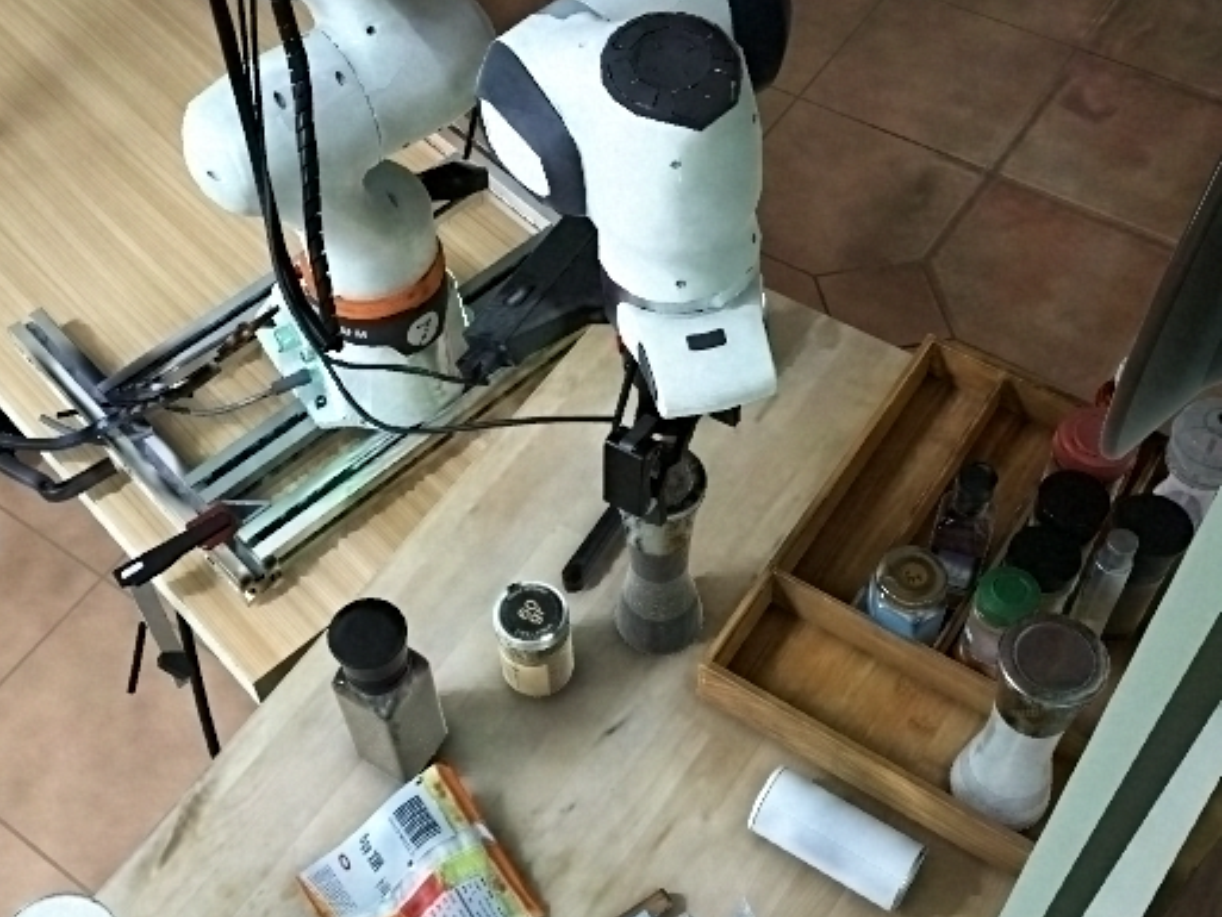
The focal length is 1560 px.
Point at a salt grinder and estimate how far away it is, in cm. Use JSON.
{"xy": [1030, 713], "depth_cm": 93.9}
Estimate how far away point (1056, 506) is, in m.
1.086
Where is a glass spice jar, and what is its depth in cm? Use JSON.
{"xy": [363, 684], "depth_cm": 103.6}
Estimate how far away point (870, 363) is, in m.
1.323
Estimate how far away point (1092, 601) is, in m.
1.065
